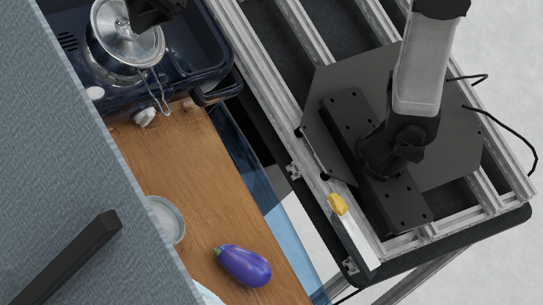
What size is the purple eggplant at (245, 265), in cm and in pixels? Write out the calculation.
Actual size ≈ 7.1 cm
Endpoints: (218, 247), (269, 281)
Size in pixels = √((269 - 218)² + (281 - 247)²) = 61 px
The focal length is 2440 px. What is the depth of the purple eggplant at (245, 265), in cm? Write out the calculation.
Depth = focal length × actual size / size in pixels = 2440 × 7.1 / 61 = 284.0 cm
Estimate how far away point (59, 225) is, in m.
2.564
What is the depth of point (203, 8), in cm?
303.2
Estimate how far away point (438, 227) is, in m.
3.139
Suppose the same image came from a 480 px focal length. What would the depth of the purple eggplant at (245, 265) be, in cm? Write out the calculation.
Depth = focal length × actual size / size in pixels = 480 × 7.1 / 61 = 55.9 cm
